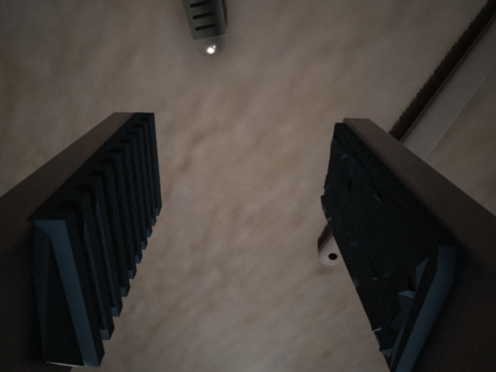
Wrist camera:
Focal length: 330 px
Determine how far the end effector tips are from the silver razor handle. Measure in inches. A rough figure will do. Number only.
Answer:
2
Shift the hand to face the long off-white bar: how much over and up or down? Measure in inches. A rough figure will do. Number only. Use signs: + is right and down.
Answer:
3, 0
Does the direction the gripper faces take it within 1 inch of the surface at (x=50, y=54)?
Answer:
no
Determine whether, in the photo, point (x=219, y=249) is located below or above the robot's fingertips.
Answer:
below
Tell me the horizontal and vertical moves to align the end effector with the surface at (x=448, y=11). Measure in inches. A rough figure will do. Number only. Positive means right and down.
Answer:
3, -1
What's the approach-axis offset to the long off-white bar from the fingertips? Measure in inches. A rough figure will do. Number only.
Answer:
2
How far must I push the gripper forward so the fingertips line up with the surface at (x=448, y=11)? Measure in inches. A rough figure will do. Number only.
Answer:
2
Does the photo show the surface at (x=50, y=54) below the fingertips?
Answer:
no
